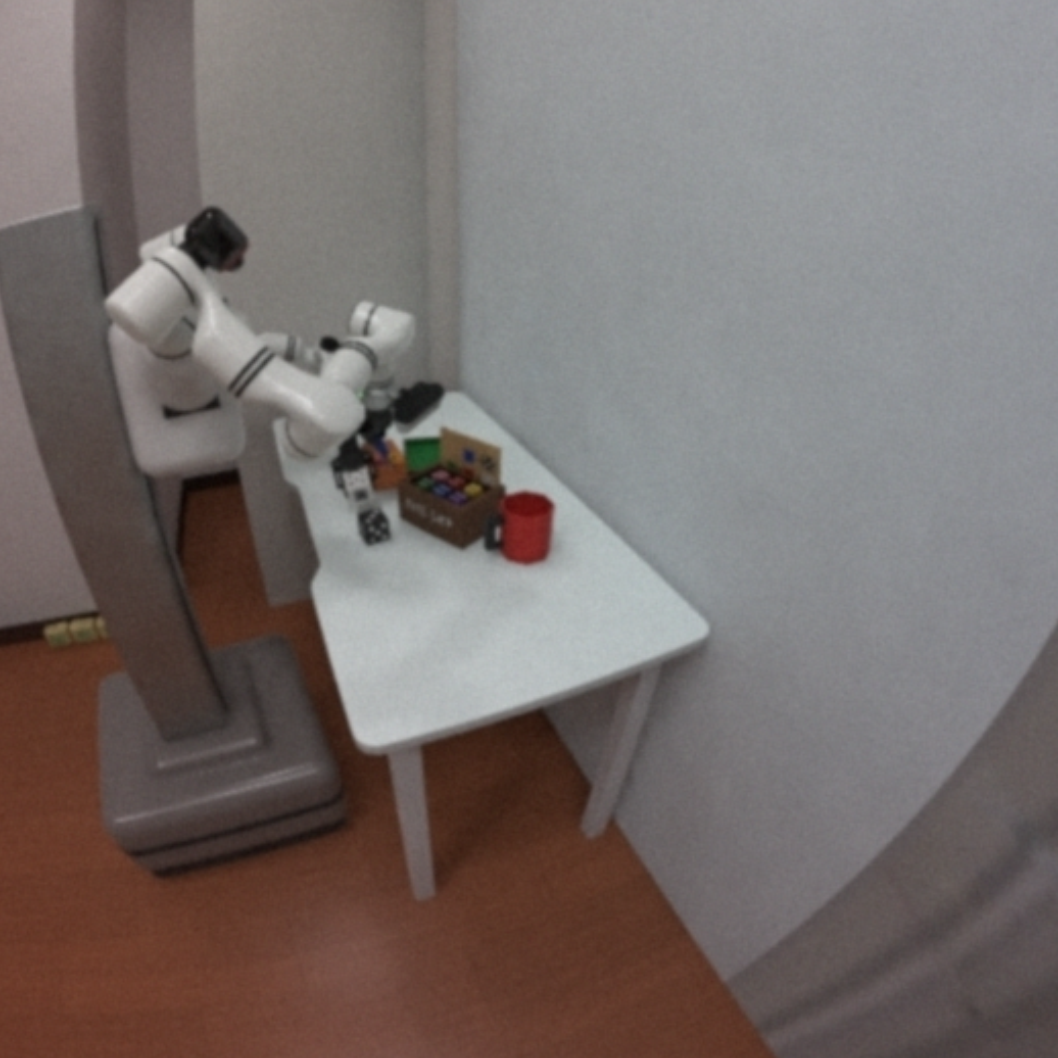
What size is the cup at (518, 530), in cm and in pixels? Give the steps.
Real size ≈ 13.5 cm
Edge pixels: (515, 563), (522, 490)
Size in the image = √((522 − 515)² + (563 − 490)²) = 73 px
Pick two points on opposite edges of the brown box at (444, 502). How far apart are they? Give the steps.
Real size ≈ 14.0 cm
Edge pixels: (429, 534), (460, 472)
Size in the image = √((460 − 429)² + (534 − 472)²) = 69 px
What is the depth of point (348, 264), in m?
1.599
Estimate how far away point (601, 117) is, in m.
0.880
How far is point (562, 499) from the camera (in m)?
1.247
